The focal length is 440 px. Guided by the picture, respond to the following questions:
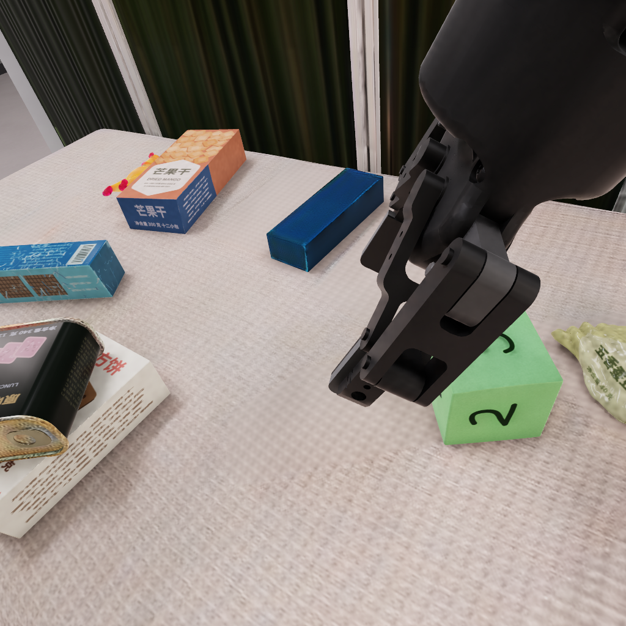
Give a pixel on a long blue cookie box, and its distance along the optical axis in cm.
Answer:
(72, 271), 47.1 cm

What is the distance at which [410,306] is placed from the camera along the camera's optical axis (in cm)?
13.2

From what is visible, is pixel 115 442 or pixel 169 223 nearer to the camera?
pixel 115 442

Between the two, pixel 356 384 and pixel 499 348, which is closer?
pixel 356 384

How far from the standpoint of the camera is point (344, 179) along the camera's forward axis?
1.793ft

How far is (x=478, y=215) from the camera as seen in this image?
13.7cm

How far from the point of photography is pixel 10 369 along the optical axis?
30.8 centimetres

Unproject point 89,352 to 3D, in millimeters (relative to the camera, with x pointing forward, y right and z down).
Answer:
(342, -174, 31)

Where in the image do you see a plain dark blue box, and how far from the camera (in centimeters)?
(346, 203), 50.5 centimeters

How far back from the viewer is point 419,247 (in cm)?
15.8

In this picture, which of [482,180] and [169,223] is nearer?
[482,180]

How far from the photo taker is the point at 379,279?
0.164 meters

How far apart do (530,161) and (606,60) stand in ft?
0.087

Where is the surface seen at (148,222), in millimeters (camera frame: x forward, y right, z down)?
(581, -218, -120)

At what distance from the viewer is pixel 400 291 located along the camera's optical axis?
0.158 m

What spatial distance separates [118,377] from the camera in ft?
1.143

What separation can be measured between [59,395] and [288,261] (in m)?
0.267

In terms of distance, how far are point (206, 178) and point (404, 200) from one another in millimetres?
450
